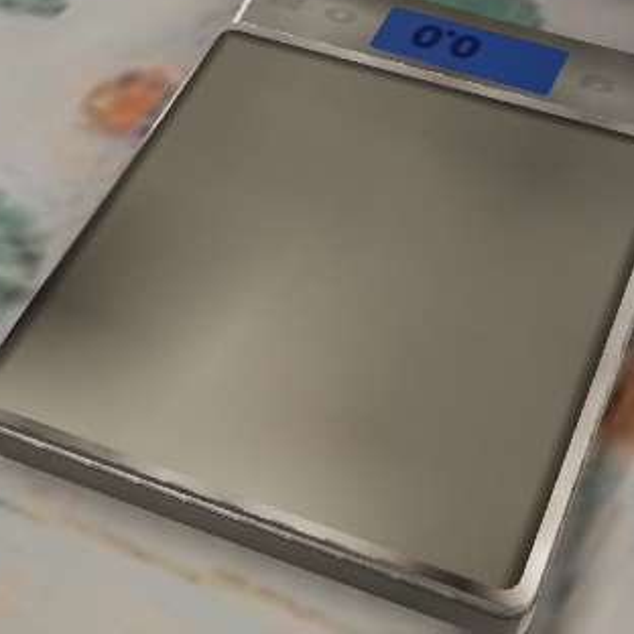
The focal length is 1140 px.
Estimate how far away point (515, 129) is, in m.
0.225
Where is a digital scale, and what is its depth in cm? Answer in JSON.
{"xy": [437, 401], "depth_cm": 19.2}
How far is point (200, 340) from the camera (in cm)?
20.0
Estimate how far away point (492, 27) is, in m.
0.249
